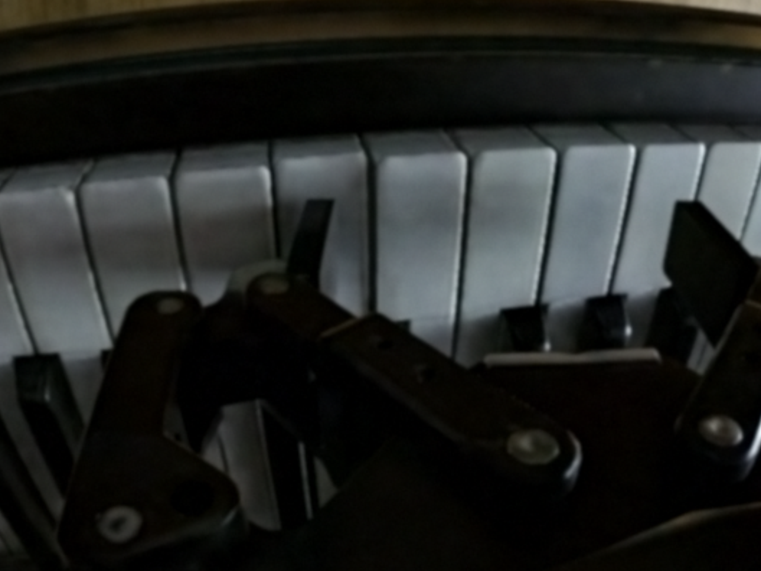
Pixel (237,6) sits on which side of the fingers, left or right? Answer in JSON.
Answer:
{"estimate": "left"}
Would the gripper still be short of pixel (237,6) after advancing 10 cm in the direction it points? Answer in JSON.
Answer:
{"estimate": false}
